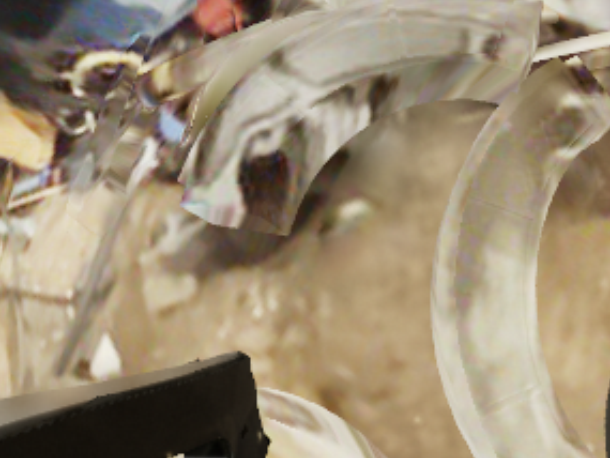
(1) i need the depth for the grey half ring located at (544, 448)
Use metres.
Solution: 0.114 metres, roughly.
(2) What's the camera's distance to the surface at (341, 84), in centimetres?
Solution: 14.4 centimetres.
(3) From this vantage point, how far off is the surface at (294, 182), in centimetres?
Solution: The depth is 15.0 centimetres.
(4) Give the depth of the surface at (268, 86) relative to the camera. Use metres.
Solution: About 0.151 metres from the camera.
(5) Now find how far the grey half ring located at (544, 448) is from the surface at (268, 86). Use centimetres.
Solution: About 13.0 centimetres.
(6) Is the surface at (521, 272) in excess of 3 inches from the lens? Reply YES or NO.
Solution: YES
